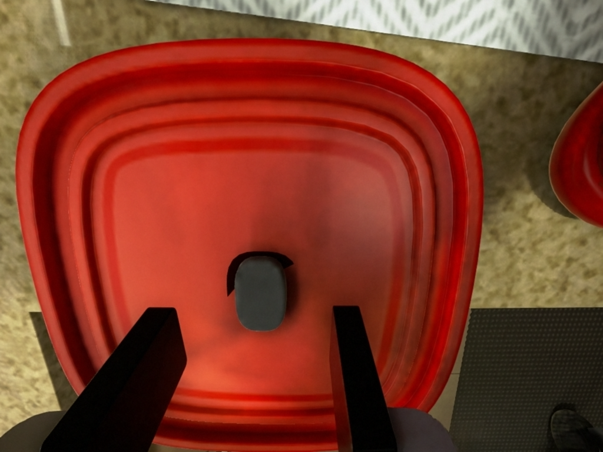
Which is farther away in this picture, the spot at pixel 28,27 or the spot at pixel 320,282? spot at pixel 28,27
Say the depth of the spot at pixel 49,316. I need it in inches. 4.2
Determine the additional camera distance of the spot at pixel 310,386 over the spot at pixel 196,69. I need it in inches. 1.3
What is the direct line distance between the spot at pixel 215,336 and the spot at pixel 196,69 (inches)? 3.8
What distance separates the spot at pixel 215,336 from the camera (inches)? 4.4
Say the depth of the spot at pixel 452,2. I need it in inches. 4.9
